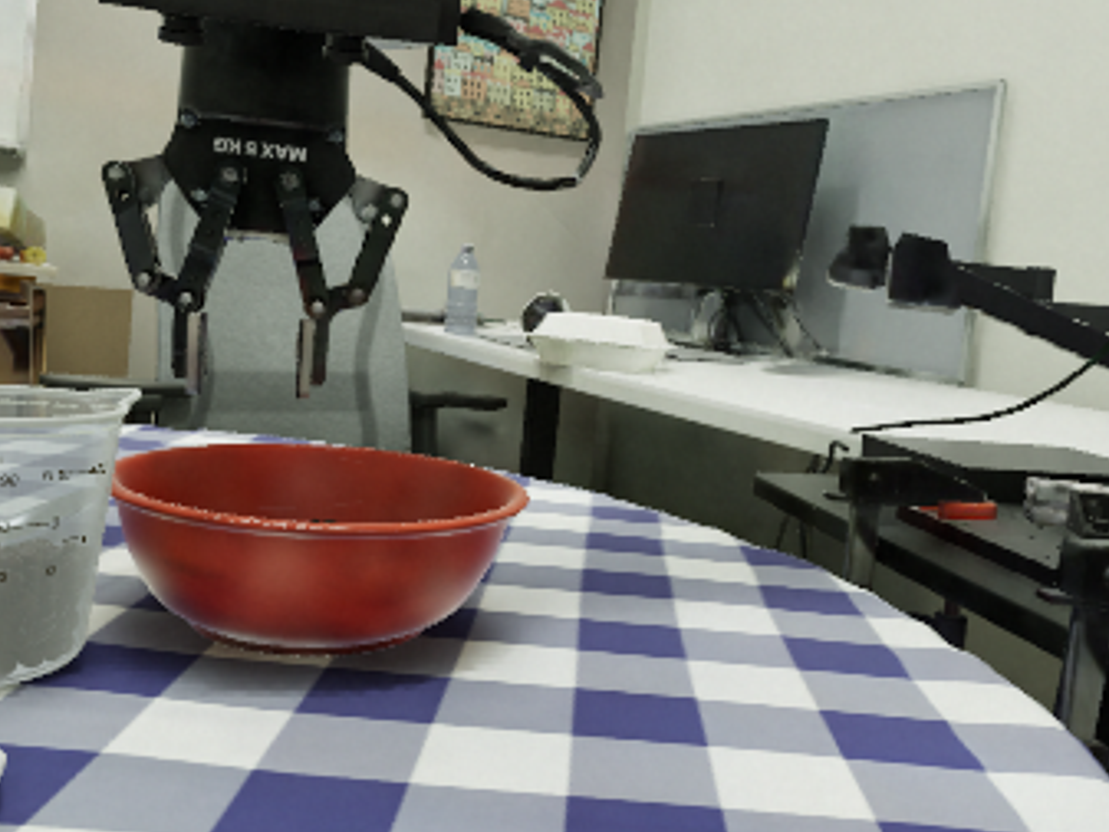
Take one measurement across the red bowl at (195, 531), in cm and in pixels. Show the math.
True size ≈ 12.8 cm
Opposite edges: (128, 550), (496, 550)
Apparent size = 496 - 128 = 368 px
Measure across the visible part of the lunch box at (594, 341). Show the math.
True size ≈ 22.8 cm
Opposite edges: (520, 334), (668, 349)
Apparent size = √((668 - 520)² + (349 - 334)²) = 149 px
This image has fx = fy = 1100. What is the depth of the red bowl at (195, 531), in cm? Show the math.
Depth = focal length × true size / apparent size = 1100 × 12.8 / 368 = 38.3 cm
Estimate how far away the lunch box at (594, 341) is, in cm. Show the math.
Depth = focal length × true size / apparent size = 1100 × 22.8 / 149 = 168.3 cm
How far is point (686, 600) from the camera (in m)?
0.508
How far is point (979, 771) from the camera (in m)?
0.347
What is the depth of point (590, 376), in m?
1.595
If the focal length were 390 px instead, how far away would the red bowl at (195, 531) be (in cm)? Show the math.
Depth = focal length × true size / apparent size = 390 × 12.8 / 368 = 13.6 cm
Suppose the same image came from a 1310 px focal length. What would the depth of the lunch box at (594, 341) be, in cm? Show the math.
Depth = focal length × true size / apparent size = 1310 × 22.8 / 149 = 200.5 cm
